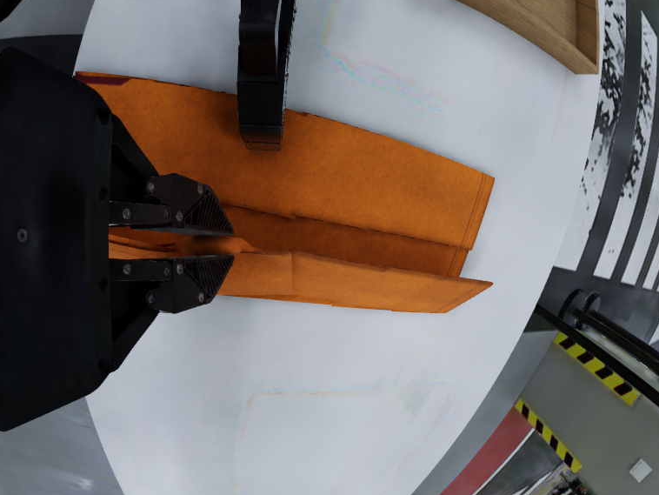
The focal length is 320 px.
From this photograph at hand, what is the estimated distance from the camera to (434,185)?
276mm

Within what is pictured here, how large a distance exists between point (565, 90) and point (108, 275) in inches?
18.49

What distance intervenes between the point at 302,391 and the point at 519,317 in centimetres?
32.3

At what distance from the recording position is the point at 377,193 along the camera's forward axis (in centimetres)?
26.4

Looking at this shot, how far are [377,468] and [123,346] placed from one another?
1.729 ft

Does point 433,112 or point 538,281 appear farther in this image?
point 538,281

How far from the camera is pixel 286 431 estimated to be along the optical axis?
0.36 metres

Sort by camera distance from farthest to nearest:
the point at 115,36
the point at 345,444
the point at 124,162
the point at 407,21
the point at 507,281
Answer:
the point at 345,444 > the point at 507,281 > the point at 407,21 > the point at 115,36 > the point at 124,162

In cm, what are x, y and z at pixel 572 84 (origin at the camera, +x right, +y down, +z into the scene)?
(31.8, -21.3, 28.9)

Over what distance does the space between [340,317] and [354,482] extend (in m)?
0.38

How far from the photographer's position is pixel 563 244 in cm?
149.4

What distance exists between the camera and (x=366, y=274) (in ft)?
0.79

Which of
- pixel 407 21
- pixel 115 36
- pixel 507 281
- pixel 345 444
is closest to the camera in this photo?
pixel 115 36

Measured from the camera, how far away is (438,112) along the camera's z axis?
0.857 ft

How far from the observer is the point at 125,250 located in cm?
17.6

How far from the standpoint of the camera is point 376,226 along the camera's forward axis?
0.28 m

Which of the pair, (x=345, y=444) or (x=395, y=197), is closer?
(x=395, y=197)

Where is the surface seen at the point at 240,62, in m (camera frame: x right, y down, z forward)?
(-0.046, -0.095, 0.139)

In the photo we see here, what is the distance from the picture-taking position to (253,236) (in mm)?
254

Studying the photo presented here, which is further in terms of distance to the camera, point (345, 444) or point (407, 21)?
point (345, 444)

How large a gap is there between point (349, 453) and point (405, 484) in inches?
9.81

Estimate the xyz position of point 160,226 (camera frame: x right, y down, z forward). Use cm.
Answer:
(-7.5, -0.9, 12.6)

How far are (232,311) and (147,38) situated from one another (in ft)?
0.81
